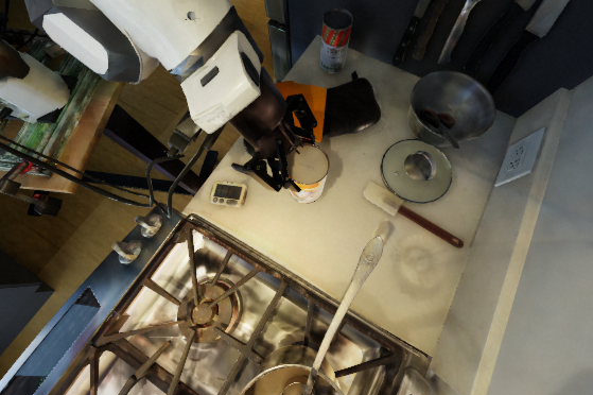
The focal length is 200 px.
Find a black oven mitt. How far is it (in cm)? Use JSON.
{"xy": [352, 110], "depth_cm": 49.6}
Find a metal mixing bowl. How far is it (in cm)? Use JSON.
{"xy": [461, 92], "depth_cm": 50.9}
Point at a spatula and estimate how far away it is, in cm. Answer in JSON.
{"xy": [390, 201], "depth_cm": 47.4}
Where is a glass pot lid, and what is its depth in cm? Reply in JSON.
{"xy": [412, 184], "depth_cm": 46.6}
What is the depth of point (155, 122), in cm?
160.2
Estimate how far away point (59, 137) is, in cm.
58.8
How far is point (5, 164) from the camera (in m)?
0.553
